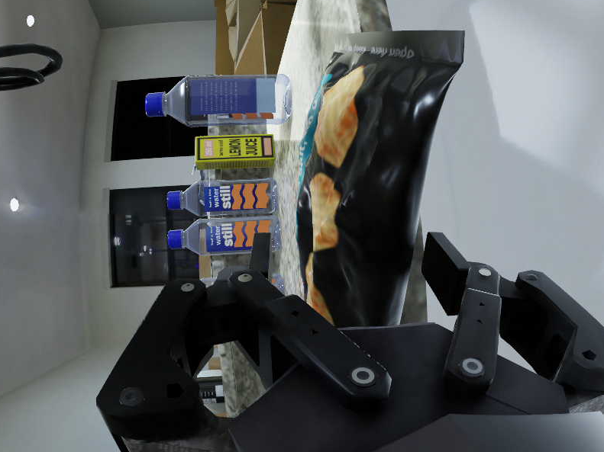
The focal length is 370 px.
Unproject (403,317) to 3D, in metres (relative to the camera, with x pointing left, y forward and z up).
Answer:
(-0.056, 0.194, -0.050)

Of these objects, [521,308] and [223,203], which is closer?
[521,308]

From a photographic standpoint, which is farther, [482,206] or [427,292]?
[427,292]

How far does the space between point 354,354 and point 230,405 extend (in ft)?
2.025

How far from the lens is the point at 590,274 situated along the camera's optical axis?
0.184 m

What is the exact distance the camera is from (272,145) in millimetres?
620

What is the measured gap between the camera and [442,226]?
339 mm

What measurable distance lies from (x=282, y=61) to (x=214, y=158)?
19.8 centimetres

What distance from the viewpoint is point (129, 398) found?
0.068m

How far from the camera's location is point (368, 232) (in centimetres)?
12.9

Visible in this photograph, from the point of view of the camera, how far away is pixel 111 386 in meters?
0.069

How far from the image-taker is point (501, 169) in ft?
0.883

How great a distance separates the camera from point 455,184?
0.337 meters

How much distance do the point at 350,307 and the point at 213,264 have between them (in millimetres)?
514

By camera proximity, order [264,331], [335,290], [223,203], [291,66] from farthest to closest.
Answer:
[223,203] → [291,66] → [335,290] → [264,331]

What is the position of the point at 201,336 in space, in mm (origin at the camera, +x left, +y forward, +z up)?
(33, 114, -36)

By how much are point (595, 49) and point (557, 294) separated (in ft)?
0.559
